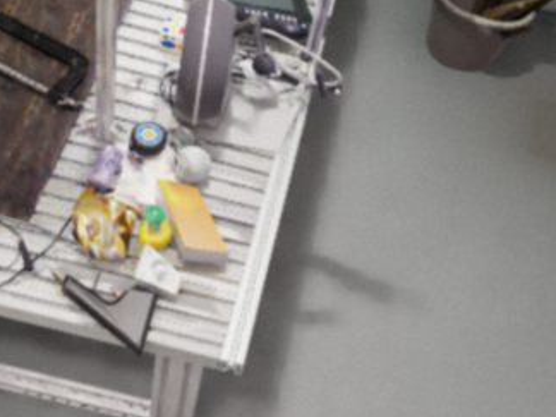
1. So how far away from us is the purple cylinder seen at 105,169 in this picture? Roughly is fine. Reply in plain English.
I'd estimate 1.8m.
2. From the camera, how far is the glue gun seen at 131,318? Roughly is fine. Reply in plain English.
About 1.6m.
3. From the camera, how far is the gold packet seen at 103,234? Roughly is fine. Reply in plain English.
Around 1.7m.
4. depth from camera for the surface at 64,52
Roughly is fine. Reply in plain English.
Roughly 1.9m.
5. From the camera, how far is the surface at 210,254? Roughly is fine. Reply in plain English.
Close to 1.7m.
6. how far between the gold packet seen at 103,234 and the glue gun seen at 131,318
Roughly is fine. Reply in plain English.
Estimated: 0.2m.
